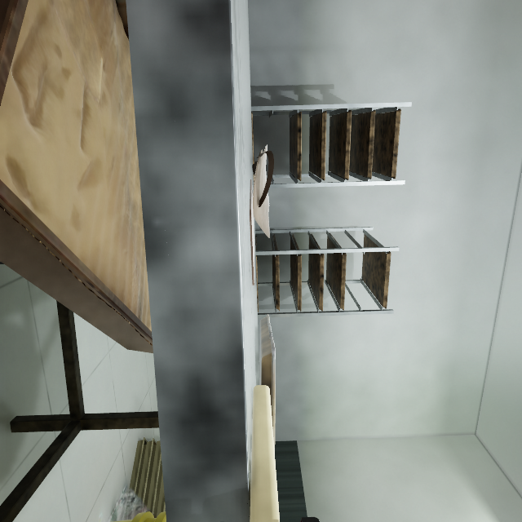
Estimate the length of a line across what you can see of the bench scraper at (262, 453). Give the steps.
True size ~ 1.3 cm
Edges: (251, 453), (274, 453)
Size in the image = 274 - 251 = 23 px
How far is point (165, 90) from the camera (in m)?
0.161
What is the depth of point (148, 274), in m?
0.174
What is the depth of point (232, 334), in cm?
17.9
